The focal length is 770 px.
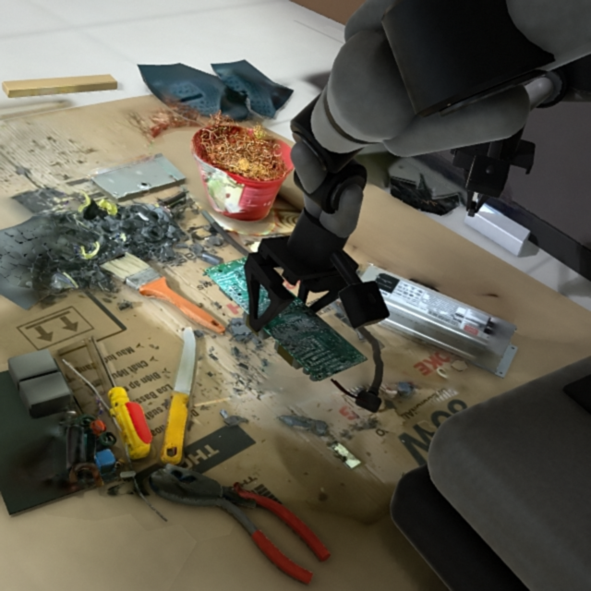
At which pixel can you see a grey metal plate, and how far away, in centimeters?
(160,176), 128.3 centimeters

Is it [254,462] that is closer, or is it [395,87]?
[395,87]

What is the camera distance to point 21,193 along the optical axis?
119.1cm

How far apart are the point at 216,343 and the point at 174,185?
405 millimetres

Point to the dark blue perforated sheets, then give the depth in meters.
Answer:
(185,80), 1.498 meters

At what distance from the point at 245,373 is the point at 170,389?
0.316 feet

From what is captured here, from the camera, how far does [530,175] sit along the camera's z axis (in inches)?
51.42

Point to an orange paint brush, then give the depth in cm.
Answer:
(137, 270), 105.8 cm

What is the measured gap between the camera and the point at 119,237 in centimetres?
109.2

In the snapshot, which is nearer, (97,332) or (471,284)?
(97,332)

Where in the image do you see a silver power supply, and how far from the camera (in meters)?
(475, 338), 1.021 meters

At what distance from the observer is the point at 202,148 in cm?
124.9

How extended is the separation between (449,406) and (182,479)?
35.2 cm

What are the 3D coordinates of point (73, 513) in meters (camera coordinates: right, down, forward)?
(-0.216, 0.212, 0.748)

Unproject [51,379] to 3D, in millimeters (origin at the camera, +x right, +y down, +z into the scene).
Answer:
(-269, 93, 849)

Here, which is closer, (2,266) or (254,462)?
(254,462)

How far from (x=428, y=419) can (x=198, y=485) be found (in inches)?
11.98

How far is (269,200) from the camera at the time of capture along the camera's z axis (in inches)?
47.62

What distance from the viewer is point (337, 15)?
7.115 feet

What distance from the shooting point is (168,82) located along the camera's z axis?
150.7 centimetres

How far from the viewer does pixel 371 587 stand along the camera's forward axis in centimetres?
73.6
